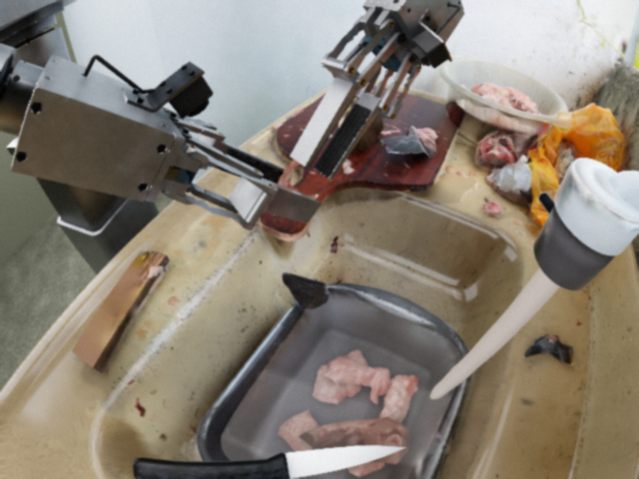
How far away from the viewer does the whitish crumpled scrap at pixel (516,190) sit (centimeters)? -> around 40.5 cm
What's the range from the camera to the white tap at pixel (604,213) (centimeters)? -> around 7.7 cm
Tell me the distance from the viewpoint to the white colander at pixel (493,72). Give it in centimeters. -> around 54.9 cm
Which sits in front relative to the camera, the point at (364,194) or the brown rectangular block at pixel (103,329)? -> the brown rectangular block at pixel (103,329)
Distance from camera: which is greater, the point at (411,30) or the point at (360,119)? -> the point at (360,119)
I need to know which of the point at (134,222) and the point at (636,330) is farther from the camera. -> the point at (134,222)
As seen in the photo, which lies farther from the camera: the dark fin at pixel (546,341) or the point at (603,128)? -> the point at (603,128)
